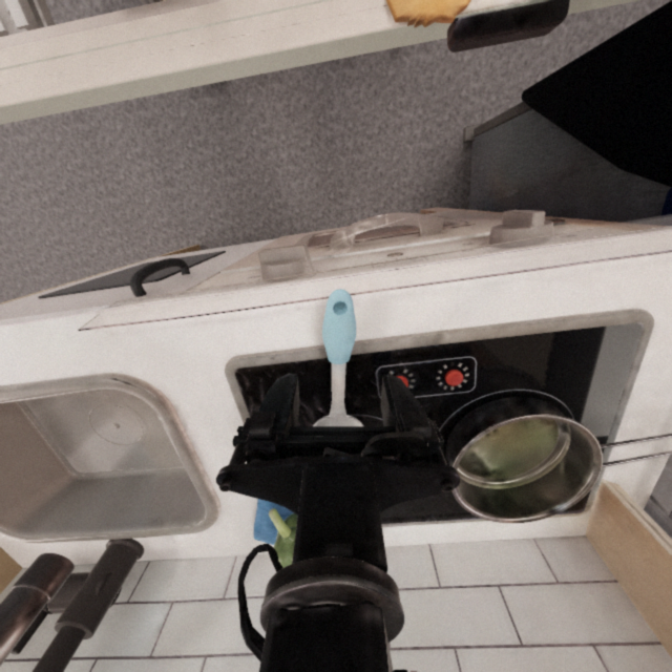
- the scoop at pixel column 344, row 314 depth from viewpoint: 0.154 metres.
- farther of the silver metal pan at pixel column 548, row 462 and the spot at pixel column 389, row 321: The silver metal pan at pixel column 548, row 462.
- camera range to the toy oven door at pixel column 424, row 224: 0.299 metres.
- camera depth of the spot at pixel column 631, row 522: 0.216 metres.
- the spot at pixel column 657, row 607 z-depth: 0.205 metres.
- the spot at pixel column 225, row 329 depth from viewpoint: 0.193 metres.
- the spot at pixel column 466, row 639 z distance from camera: 0.224 metres.
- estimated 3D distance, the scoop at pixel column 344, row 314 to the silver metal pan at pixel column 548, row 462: 0.209 metres.
